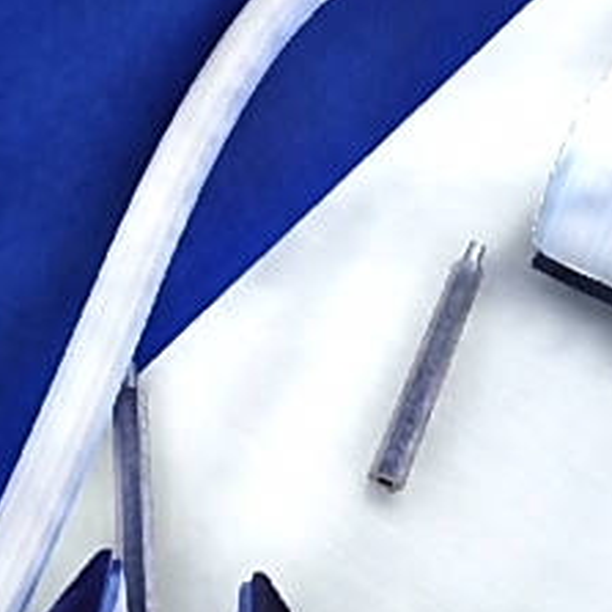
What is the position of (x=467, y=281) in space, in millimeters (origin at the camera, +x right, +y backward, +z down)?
(27, -157, -4)

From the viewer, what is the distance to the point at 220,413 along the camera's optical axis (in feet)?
0.48

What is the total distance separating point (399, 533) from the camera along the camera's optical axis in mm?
135

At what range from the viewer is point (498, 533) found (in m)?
0.14

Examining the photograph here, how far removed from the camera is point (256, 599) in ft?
0.33

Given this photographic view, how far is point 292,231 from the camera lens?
0.17m

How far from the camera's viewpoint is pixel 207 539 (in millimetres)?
133

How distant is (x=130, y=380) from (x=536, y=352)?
6.6 cm

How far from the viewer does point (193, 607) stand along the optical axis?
0.13 meters

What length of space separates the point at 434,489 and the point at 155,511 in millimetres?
41

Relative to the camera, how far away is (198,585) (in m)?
0.13

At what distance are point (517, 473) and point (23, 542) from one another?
78 mm

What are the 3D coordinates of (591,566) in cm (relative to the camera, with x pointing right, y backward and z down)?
(3.9, -13.3, 3.6)

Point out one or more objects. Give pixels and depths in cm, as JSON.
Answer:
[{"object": "metal spacer", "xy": [402, 459], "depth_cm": 13.6}]
